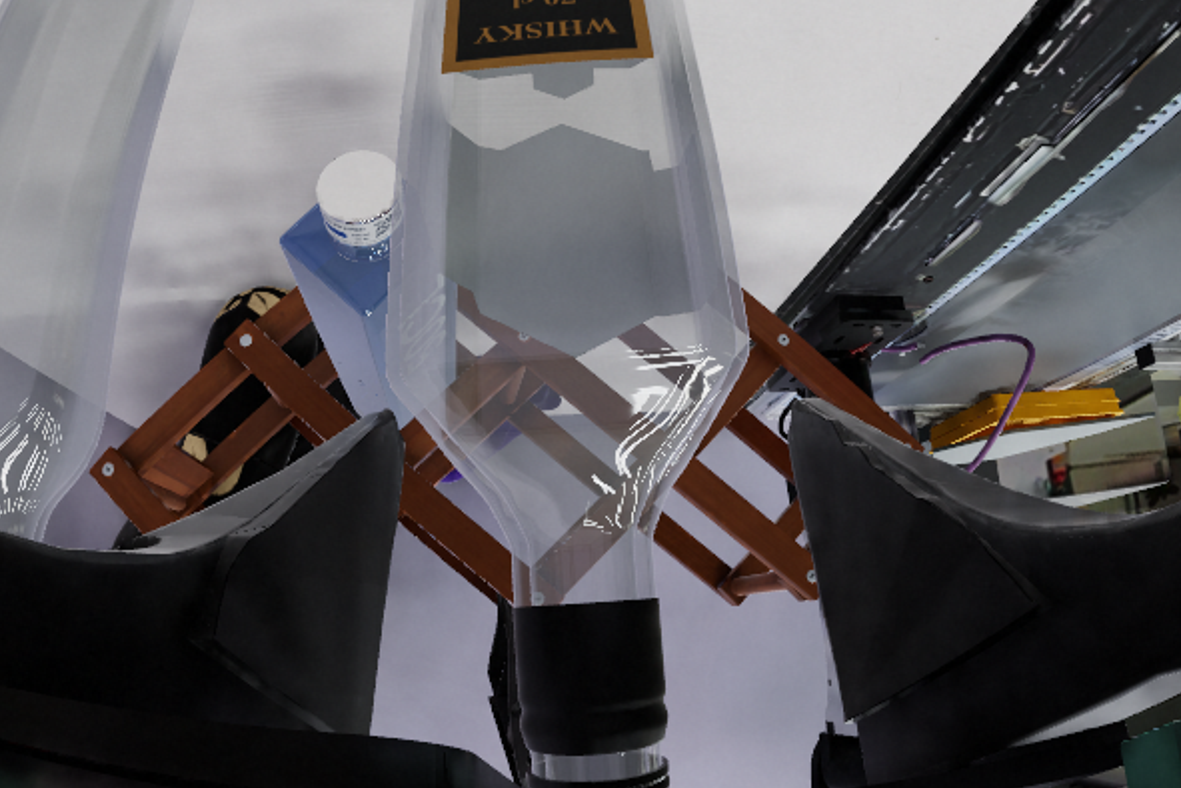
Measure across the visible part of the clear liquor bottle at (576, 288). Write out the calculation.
Actual size ≈ 6.4 cm
Endpoints: (387, 288), (741, 288)
Size in pixels = 741 - 387 = 354 px
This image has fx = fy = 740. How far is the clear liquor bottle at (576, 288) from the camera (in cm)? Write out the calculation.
Distance from the camera = focal length * actual size / size in pixels = 740 * 6.4 / 354 = 13.4 cm
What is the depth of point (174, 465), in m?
0.394
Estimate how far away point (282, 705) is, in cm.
9.3
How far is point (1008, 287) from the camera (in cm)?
56.9
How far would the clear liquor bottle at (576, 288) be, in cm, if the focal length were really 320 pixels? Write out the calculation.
Distance from the camera = focal length * actual size / size in pixels = 320 * 6.4 / 354 = 5.8 cm
